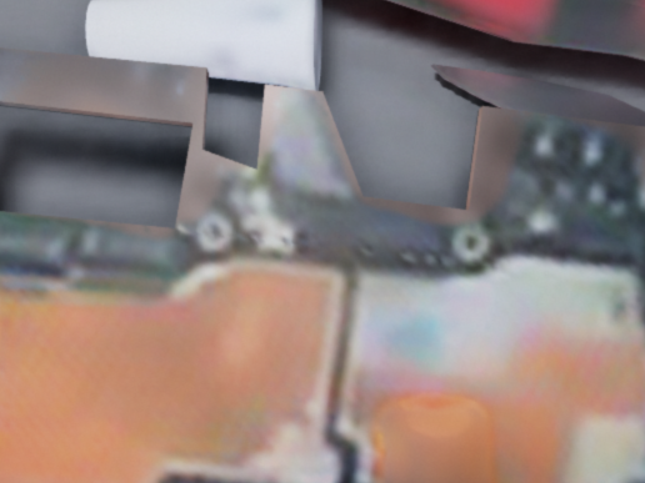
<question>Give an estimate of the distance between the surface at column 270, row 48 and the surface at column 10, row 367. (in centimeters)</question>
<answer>3.8cm</answer>
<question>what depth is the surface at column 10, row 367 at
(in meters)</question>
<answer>0.093m</answer>
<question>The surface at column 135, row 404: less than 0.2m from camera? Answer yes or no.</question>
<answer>Yes</answer>
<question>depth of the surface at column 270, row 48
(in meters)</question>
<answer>0.105m</answer>
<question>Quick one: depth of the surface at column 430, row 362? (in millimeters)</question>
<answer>94mm</answer>
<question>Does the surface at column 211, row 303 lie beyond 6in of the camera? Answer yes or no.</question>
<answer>No</answer>
